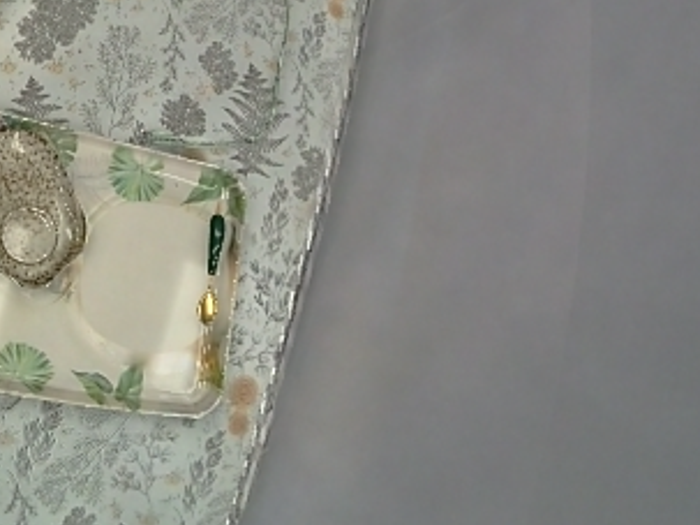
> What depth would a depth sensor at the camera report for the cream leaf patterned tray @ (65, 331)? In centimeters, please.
68.0 centimeters.
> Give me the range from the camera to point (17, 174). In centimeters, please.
65.3 centimeters.
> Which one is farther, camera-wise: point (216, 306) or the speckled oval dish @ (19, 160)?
Point (216, 306).
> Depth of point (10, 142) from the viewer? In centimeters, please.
64.9 centimeters.
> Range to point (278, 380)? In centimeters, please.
85.8 centimeters.
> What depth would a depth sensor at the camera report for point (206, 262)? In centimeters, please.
78.6 centimeters.
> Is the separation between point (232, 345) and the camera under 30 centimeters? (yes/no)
No.
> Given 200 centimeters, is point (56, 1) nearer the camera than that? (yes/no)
Yes.
